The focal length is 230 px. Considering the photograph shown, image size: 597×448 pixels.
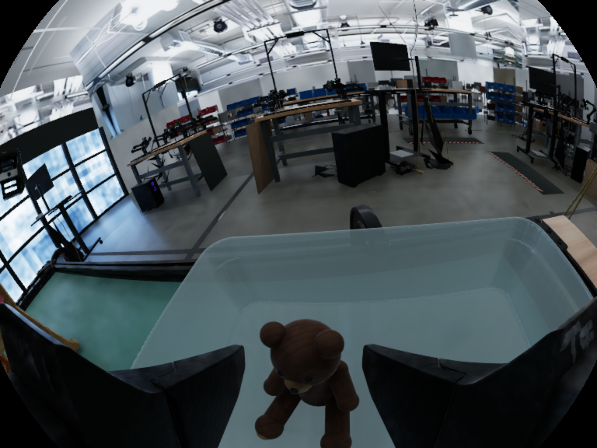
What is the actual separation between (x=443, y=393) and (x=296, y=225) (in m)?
1.867

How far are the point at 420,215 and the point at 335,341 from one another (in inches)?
72.79

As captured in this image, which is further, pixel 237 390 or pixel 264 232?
pixel 264 232

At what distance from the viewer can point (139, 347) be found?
159 millimetres

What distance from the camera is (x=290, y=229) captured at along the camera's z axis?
1855 millimetres

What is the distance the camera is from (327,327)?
0.090 meters

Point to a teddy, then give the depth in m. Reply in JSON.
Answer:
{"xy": [315, 367], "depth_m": 0.075}

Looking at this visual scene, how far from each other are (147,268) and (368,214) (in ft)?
0.862

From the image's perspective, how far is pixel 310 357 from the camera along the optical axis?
7.6 centimetres

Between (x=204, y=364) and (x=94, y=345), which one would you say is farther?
(x=94, y=345)

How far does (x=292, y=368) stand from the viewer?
7.5 centimetres

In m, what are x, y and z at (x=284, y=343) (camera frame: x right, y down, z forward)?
(-0.005, 0.048, 0.081)

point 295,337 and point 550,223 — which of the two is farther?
point 550,223

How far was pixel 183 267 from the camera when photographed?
0.223m

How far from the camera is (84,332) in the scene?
173mm

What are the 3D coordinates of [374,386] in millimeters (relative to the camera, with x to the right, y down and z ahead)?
(25, 55, 59)

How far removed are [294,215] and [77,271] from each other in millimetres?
1811

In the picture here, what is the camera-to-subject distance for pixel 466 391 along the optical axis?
0.025 metres
